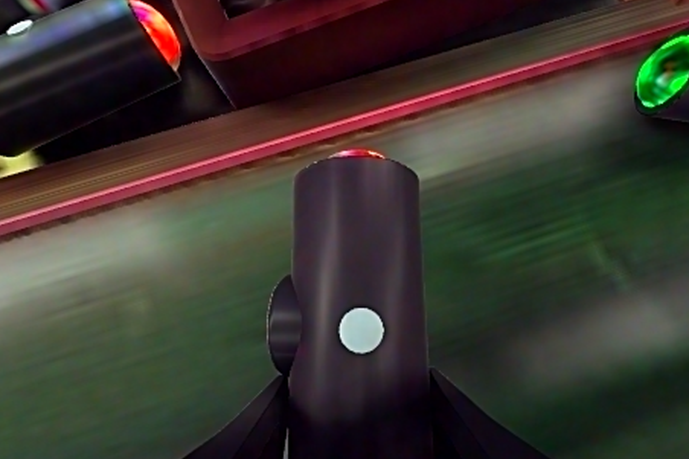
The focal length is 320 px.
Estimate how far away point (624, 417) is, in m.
0.168
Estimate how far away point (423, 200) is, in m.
0.186
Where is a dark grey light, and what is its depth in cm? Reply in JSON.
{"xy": [16, 113], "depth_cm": 15.2}
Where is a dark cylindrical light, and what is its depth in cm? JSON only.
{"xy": [343, 395], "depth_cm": 8.2}
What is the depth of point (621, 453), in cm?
16.5
